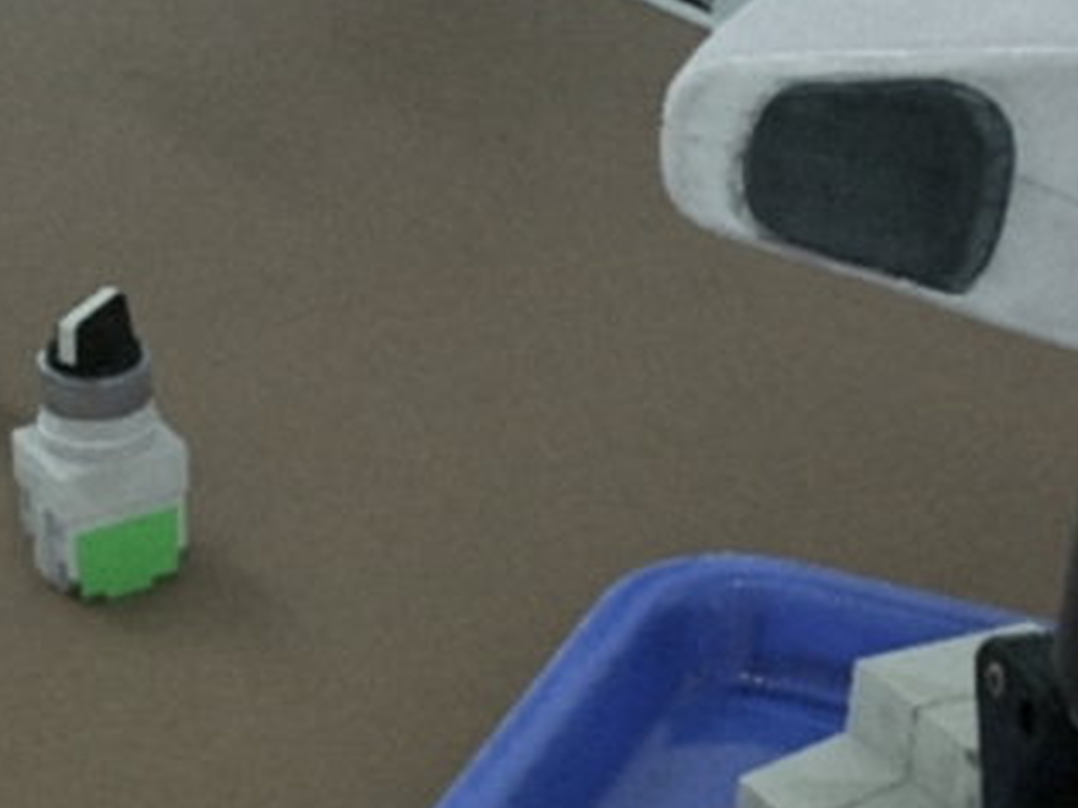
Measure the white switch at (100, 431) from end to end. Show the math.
True size ≈ 7.5 cm
Edges: (100, 287), (100, 592)
Apparent size = 592 − 287 = 305 px
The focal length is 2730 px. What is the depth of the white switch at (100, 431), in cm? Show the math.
Depth = focal length × true size / apparent size = 2730 × 7.5 / 305 = 67.1 cm
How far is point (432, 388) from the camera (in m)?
0.765
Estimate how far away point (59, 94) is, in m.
0.961
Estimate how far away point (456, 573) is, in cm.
67.9
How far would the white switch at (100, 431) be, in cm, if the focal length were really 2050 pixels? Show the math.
Depth = focal length × true size / apparent size = 2050 × 7.5 / 305 = 50.4 cm
